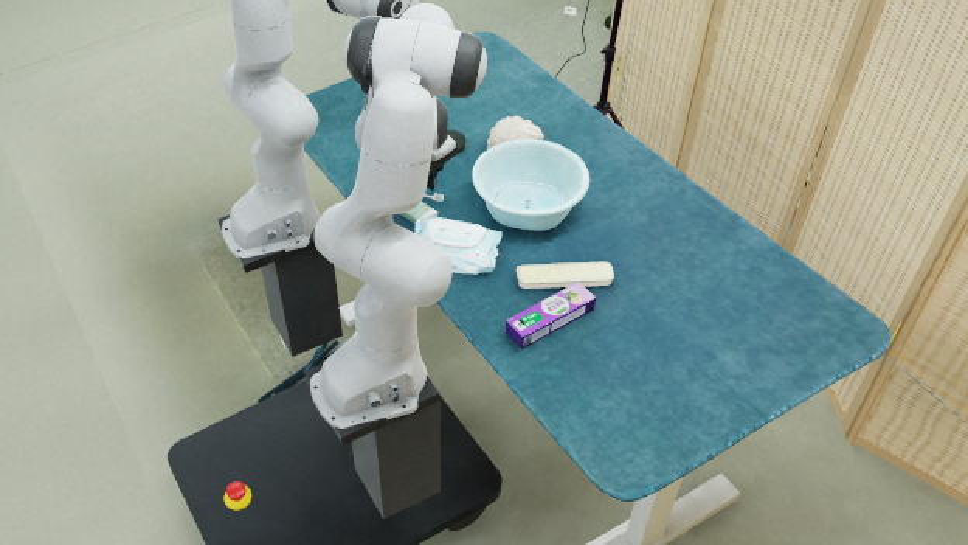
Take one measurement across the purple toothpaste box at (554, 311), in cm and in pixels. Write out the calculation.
Real span ≈ 19.1 cm
Opposite edges: (510, 336), (590, 292)
Span in pixels = sqrt((590 - 510)^2 + (336 - 292)^2) = 91 px
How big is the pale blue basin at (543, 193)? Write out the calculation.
Real span ≈ 25.1 cm
Opposite edges: (473, 183), (589, 183)
Span in pixels = 589 - 473 = 116 px
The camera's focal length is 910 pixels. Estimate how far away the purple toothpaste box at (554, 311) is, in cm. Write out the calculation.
Distance from the camera = focal length * real span / span in pixels = 910 * 19.1 / 91 = 191.0 cm
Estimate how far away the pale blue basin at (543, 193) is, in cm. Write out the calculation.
Distance from the camera = focal length * real span / span in pixels = 910 * 25.1 / 116 = 196.9 cm
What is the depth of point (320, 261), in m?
2.10
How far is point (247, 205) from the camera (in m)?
1.99
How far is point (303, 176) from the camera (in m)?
1.95
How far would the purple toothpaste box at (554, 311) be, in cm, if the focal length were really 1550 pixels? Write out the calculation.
Distance from the camera = focal length * real span / span in pixels = 1550 * 19.1 / 91 = 325.3 cm
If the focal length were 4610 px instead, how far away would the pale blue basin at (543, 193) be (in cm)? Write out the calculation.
Distance from the camera = focal length * real span / span in pixels = 4610 * 25.1 / 116 = 997.5 cm
